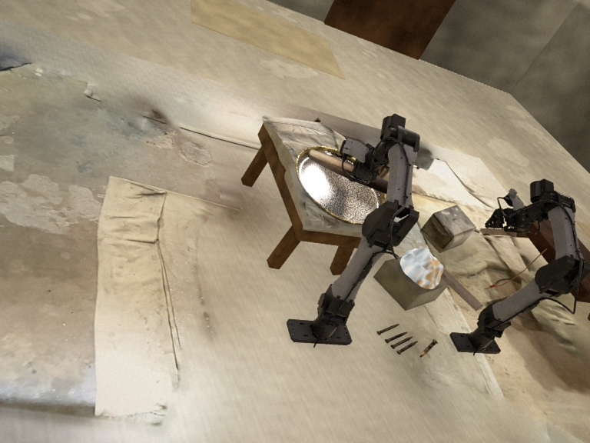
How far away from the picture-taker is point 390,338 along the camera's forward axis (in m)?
1.65

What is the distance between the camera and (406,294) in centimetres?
178.0

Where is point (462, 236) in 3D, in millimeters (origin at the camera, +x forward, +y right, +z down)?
(2210, 698, 62)

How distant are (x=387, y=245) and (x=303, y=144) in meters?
0.50

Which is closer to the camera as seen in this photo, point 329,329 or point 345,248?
point 329,329

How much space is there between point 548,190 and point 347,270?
2.506 feet

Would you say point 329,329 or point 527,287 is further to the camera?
point 527,287

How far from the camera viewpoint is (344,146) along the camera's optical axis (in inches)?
58.95

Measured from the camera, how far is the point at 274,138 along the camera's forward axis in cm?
171.5

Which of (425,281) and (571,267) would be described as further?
(425,281)

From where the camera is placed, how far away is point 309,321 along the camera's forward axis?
153.2 centimetres

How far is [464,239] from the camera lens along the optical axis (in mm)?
2268

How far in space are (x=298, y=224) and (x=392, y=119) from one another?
1.284 ft

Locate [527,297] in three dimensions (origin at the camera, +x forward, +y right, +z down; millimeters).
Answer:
(1624, 710, 231)

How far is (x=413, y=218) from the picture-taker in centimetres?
129.3

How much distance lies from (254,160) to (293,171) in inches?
14.21

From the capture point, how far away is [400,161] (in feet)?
4.41
